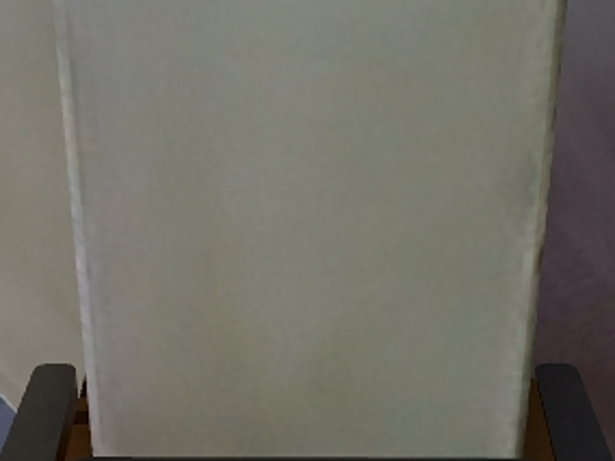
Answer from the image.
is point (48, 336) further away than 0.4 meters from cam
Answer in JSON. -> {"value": false}
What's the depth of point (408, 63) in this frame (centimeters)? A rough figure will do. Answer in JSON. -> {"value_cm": 11}
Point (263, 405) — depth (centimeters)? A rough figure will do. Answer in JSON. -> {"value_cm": 12}
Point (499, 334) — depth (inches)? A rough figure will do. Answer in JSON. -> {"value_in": 5}
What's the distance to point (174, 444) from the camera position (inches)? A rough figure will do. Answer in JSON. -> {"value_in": 5}
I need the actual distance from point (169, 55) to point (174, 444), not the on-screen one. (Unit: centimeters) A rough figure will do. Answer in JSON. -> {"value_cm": 4}
